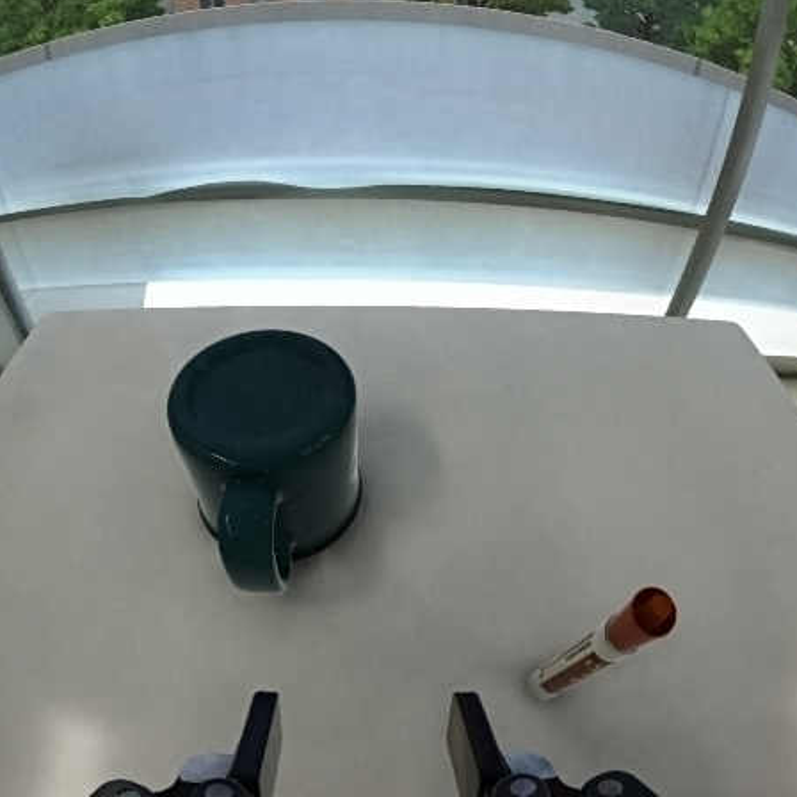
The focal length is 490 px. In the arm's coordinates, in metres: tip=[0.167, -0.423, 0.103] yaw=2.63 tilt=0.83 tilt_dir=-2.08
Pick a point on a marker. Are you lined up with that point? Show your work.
Marker: at (595, 643)
Spot straight below the gripper: (359, 735)
Offset right in the picture ≈ 0.087 m
Offset up in the picture ≈ 0.020 m
Picture right, in the arm's axes = (cos(yaw), sin(yaw)) = (cos(2.63), sin(2.63)) = (-0.872, 0.490)
Picture up, in the arm's axes = (-sin(yaw), cos(yaw)) = (-0.490, -0.872)
Move = offset right × picture right + offset up × picture up = 0.087 × (-0.872, 0.490) + 0.020 × (-0.490, -0.872) = (-0.086, 0.025) m
New position = tip + move = (0.167, -0.423) + (-0.086, 0.025) = (0.081, -0.398) m
Distance to move = √((-0.086)² + 0.025²) = 0.090 m
Lined up (within 0.02 m)? 0.090 ≥ 0.02, so no
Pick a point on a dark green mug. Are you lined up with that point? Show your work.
Dark green mug: at (271, 401)
Spot straight below the gripper: (359, 735)
Offset right in the picture ≈ -0.043 m
Offset up in the picture ≈ 0.141 m
Picture right, in the arm's axes = (cos(yaw), sin(yaw)) = (cos(2.63), sin(2.63)) = (-0.872, 0.490)
Picture up, in the arm's axes = (-sin(yaw), cos(yaw)) = (-0.490, -0.872)
Move = offset right × picture right + offset up × picture up = -0.043 × (-0.872, 0.490) + 0.141 × (-0.490, -0.872) = (-0.032, -0.144) m
New position = tip + move = (0.167, -0.423) + (-0.032, -0.144) = (0.135, -0.567) m
Distance to move = √((-0.032)² + (-0.144)²) = 0.148 m
Lined up (within 0.02 m)? 0.148 ≥ 0.02, so no
